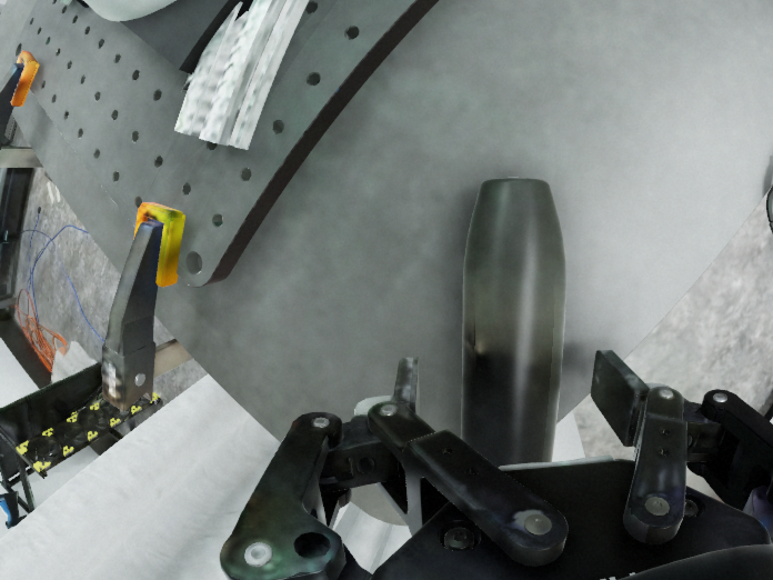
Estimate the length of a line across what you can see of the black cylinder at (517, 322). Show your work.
Real size: about 3.7 cm
Edges: (463, 321), (565, 323)
Apparent size = sqrt((565 - 463)^2 + (323 - 321)^2) = 102 px
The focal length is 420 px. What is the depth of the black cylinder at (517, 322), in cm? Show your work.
Distance = focal length * real size / apparent size = 420 * 3.7 / 102 = 15.2 cm
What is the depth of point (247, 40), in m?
0.13
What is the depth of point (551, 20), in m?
0.15
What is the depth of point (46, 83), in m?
0.17
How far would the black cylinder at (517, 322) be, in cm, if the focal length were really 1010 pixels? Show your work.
Distance = focal length * real size / apparent size = 1010 * 3.7 / 102 = 36.6 cm
